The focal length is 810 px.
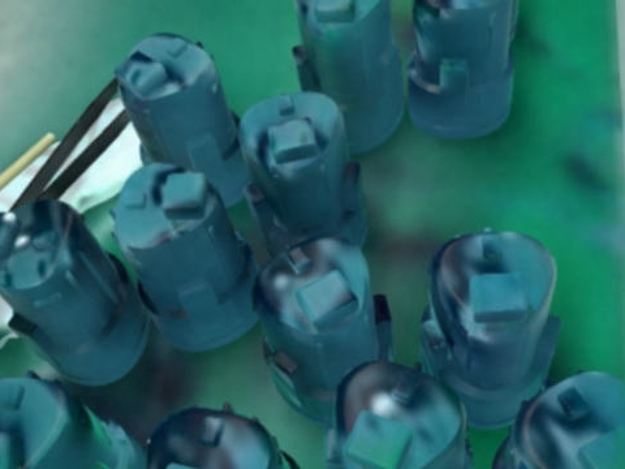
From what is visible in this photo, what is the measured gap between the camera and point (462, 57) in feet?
1.043

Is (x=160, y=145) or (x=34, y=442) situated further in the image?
(x=160, y=145)

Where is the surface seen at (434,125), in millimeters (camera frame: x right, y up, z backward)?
(53, 47, -351)

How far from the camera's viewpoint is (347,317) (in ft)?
0.775

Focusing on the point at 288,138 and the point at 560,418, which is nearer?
the point at 560,418

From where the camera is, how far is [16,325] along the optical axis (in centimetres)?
27.8

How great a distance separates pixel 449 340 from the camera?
0.825 feet

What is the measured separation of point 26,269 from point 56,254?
10 mm

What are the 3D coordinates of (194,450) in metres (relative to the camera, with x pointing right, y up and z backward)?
(-0.032, -0.058, -0.220)

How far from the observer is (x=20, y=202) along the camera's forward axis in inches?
13.17

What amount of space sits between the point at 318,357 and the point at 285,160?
6.6 cm

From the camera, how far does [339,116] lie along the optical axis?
11.02 inches

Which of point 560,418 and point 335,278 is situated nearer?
point 560,418

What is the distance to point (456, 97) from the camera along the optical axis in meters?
0.330

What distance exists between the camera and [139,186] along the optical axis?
272 mm

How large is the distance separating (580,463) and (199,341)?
151mm

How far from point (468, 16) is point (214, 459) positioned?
0.603ft
